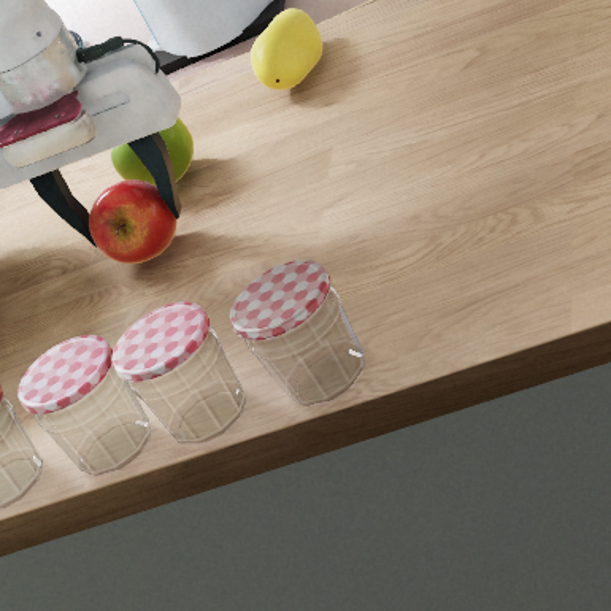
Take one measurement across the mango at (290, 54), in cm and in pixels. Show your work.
Real size ~ 6.1 cm
Opposite edges: (265, 29), (308, 72)
Size in the image = sqrt((308 - 265)**2 + (72 - 29)**2) = 61 px
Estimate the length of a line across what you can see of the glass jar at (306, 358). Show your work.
Real size ~ 7.7 cm
Opposite edges: (274, 379), (353, 329)
Size in the image = sqrt((353 - 274)**2 + (379 - 329)**2) = 93 px
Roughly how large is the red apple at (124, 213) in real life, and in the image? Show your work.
Real size ~ 7.8 cm
Opposite edges: (108, 187), (152, 258)
Size in the image = sqrt((152 - 108)**2 + (258 - 187)**2) = 84 px
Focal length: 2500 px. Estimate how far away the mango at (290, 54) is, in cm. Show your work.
Depth = focal length * real size / size in the image = 2500 * 6.1 / 61 = 250.0 cm
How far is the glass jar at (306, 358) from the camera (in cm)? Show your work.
Depth = focal length * real size / size in the image = 2500 * 7.7 / 93 = 207.0 cm
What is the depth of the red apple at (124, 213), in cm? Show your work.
Depth = focal length * real size / size in the image = 2500 * 7.8 / 84 = 232.1 cm
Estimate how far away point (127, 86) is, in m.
2.244
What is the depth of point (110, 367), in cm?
208.3
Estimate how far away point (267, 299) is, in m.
2.029
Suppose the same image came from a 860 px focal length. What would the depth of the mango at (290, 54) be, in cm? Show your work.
Depth = focal length * real size / size in the image = 860 * 6.1 / 61 = 86.0 cm
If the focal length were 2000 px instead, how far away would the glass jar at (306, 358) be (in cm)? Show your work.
Depth = focal length * real size / size in the image = 2000 * 7.7 / 93 = 165.6 cm
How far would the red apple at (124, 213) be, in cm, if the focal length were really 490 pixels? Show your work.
Depth = focal length * real size / size in the image = 490 * 7.8 / 84 = 45.5 cm
